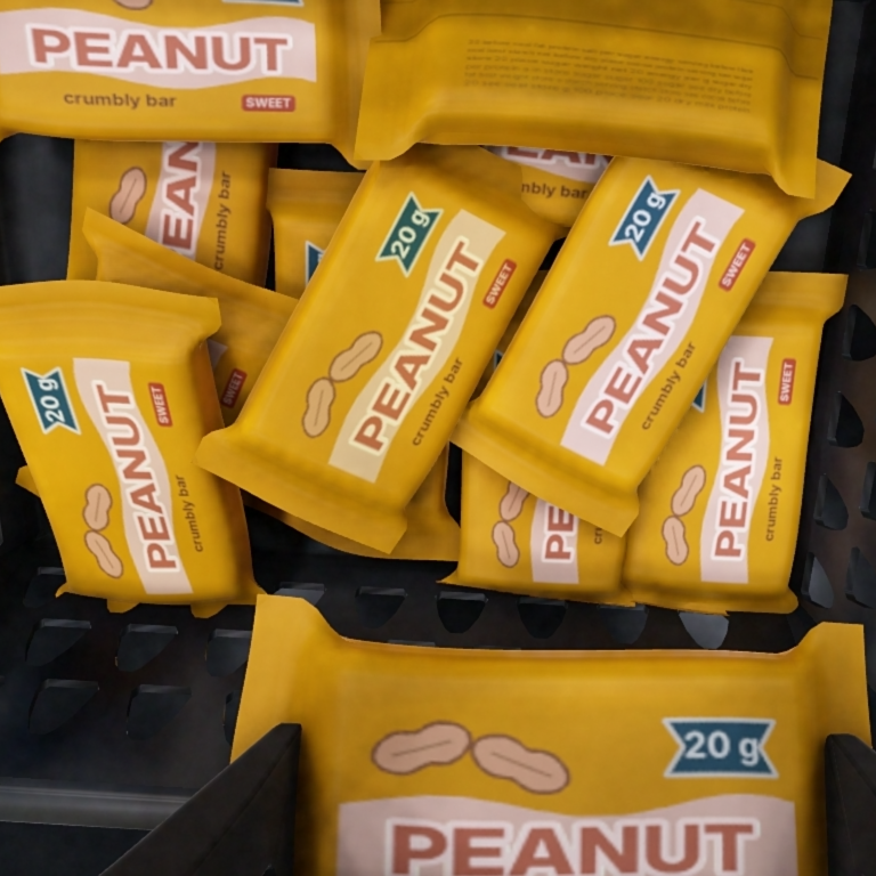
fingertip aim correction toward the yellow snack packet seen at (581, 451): 0.3 cm right / 0.9 cm up
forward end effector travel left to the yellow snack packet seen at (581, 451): 6.5 cm
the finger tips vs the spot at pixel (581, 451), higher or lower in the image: lower
